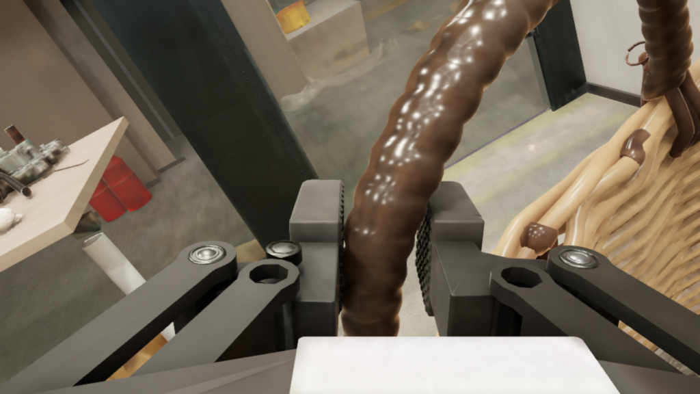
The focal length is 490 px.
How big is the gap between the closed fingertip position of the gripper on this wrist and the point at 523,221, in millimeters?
60

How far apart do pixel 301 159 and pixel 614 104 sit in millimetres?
1084

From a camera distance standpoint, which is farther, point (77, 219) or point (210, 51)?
point (210, 51)

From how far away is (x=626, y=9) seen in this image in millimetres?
1448

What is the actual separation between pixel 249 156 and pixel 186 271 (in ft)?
4.96

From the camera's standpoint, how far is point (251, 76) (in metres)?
1.45

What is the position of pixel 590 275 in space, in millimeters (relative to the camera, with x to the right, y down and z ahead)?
(31, 10, 62)

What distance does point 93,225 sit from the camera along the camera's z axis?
1177 mm

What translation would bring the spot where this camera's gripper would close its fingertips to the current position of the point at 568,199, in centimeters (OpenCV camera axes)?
(5.4, -0.5, 3.9)

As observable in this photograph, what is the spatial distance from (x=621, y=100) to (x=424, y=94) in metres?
1.86

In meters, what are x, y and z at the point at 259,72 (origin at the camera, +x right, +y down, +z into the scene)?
(-0.268, -0.368, 1.447)

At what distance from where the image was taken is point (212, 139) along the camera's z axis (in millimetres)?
1485

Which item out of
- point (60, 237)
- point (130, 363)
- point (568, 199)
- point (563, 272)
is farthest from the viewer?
point (130, 363)

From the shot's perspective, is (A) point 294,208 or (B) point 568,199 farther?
(B) point 568,199

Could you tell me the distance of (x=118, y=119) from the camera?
54.50 inches

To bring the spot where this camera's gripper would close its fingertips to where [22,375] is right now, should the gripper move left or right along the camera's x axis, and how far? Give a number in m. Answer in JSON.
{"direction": "left", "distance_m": 0.036}

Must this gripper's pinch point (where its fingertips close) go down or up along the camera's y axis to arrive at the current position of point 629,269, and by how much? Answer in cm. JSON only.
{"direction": "down", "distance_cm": 1.9}

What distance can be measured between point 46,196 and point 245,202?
65.8 centimetres

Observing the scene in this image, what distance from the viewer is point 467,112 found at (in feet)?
0.24

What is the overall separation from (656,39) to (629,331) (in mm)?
116

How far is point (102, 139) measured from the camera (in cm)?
123.6

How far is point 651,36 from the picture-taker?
0.13m

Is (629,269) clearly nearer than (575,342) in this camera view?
No

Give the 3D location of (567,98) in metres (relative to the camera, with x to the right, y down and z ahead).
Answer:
(0.801, -0.361, 1.796)

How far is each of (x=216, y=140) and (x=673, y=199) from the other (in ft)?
4.70

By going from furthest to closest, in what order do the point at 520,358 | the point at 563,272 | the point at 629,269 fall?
the point at 629,269, the point at 563,272, the point at 520,358

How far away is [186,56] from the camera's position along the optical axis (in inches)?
54.12
